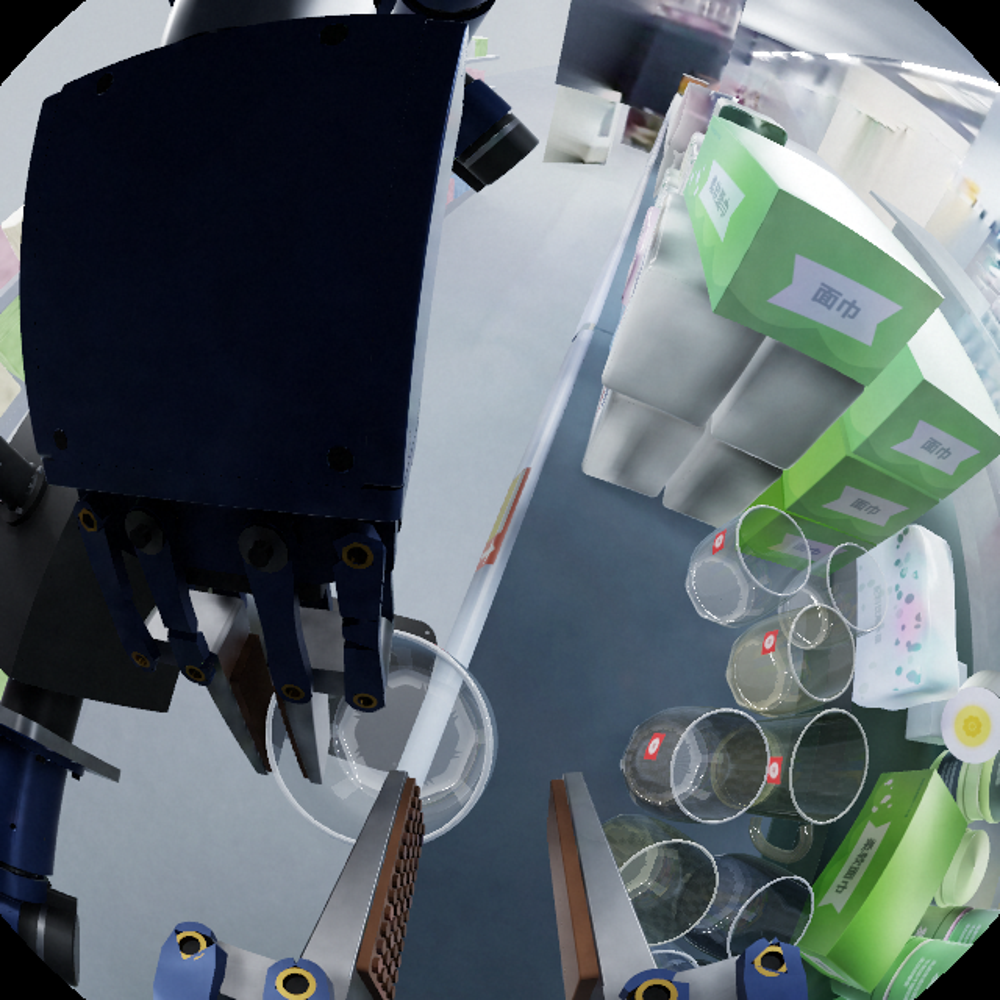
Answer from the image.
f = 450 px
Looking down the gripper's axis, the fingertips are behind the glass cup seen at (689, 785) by 167 millimetres.
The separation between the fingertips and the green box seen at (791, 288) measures 255 millimetres.
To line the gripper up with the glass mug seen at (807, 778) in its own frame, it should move 247 millimetres to the right and 162 millimetres down.
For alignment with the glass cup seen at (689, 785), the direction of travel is right.
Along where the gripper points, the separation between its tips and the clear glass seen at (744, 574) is 190 millimetres.
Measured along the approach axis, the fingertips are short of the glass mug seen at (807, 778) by 138 millimetres.
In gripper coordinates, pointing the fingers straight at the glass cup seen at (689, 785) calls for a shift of 151 millimetres to the right and 165 millimetres down.
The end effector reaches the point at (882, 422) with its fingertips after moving 255 millimetres to the right, 112 millimetres up and 138 millimetres forward.
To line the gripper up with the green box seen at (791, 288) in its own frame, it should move 153 millimetres to the right and 174 millimetres up.
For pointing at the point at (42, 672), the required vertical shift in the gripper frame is down.
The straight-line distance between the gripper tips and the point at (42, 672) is 384 millimetres.
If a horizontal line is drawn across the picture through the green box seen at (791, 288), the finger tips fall below it.
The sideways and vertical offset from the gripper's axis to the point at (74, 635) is 356 millimetres to the left and 55 millimetres down.
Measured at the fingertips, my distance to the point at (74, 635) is 389 millimetres.
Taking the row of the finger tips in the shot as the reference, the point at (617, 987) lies below it.
